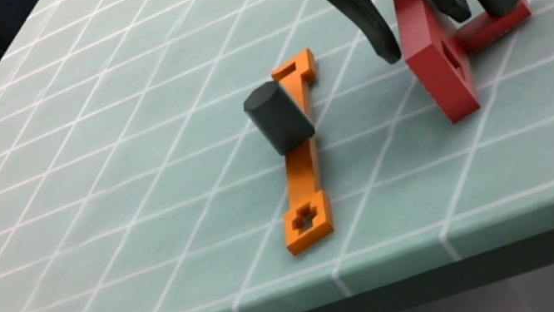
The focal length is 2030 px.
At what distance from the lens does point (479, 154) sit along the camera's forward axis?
70.9 cm

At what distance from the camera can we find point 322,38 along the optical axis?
88.0 centimetres

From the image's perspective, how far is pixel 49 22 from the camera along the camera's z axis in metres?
1.144

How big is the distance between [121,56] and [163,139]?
128mm

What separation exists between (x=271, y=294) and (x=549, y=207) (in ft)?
0.389

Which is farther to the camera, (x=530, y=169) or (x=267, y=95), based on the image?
(x=267, y=95)

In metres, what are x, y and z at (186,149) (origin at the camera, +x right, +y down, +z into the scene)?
(-0.039, -0.003, 0.880)

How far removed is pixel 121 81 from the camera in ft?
3.265

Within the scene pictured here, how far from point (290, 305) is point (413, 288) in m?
0.047

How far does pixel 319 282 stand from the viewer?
713 mm

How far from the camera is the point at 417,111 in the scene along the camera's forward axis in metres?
0.765

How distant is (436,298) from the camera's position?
70.8 centimetres

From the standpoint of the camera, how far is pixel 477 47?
77.2cm

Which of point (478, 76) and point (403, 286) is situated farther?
point (478, 76)

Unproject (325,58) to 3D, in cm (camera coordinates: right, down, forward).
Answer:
(2.1, -4.1, 86.1)

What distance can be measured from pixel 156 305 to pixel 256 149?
9.0cm

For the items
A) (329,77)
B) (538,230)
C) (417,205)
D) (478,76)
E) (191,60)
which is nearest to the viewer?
(538,230)
